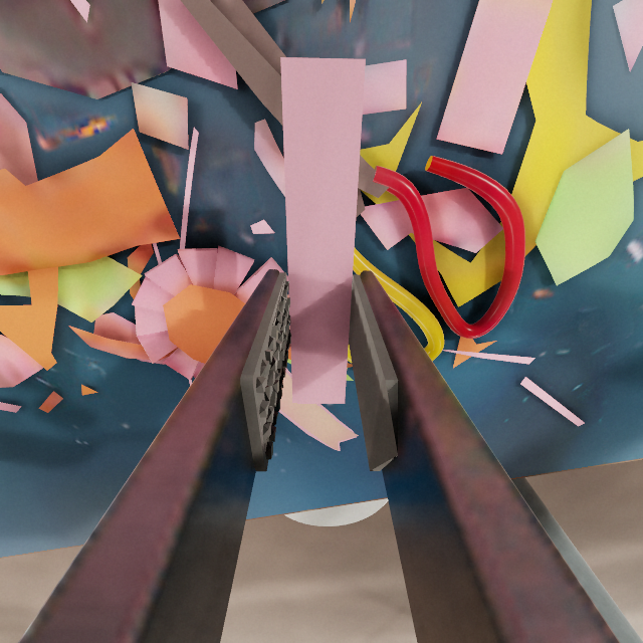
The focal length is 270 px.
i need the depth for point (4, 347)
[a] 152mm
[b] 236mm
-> [a]
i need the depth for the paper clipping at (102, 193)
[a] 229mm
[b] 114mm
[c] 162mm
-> [b]
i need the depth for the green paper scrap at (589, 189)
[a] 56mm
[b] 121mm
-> [b]
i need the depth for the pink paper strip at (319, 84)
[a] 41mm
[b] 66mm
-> [b]
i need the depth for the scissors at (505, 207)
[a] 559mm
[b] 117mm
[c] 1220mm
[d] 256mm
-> [b]
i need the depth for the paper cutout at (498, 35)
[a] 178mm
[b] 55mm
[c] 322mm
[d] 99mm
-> [d]
